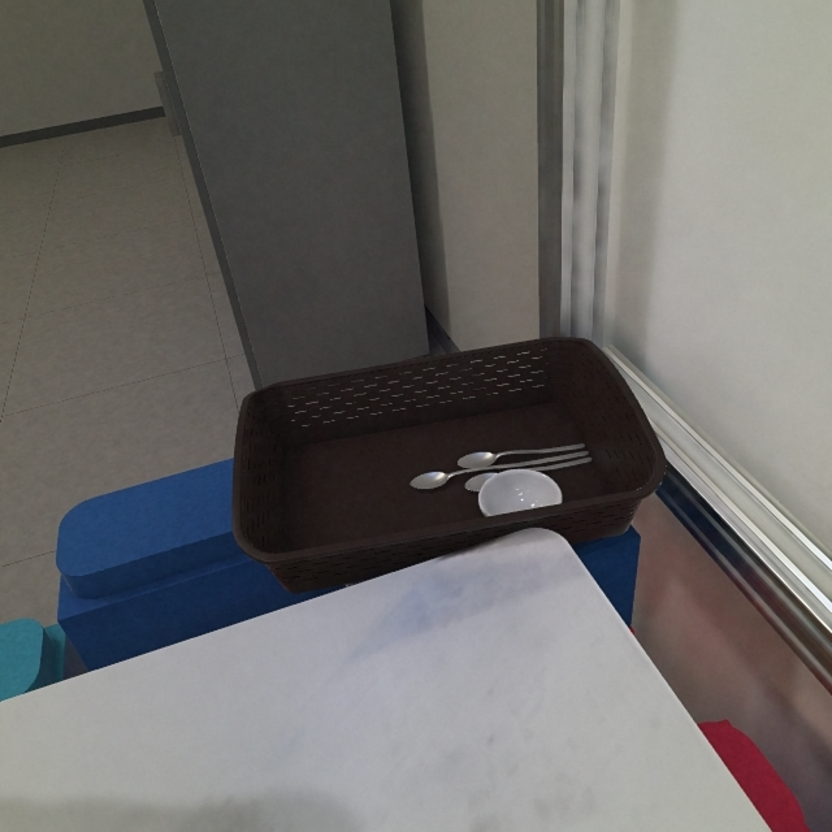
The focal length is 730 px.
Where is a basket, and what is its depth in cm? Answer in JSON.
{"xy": [325, 490], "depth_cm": 82.8}
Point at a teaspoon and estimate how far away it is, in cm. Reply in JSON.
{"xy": [469, 460], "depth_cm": 83.9}
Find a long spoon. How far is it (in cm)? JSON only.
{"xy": [425, 481], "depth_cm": 81.9}
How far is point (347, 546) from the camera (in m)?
0.649
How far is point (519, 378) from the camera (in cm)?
89.8
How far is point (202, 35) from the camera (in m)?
1.349
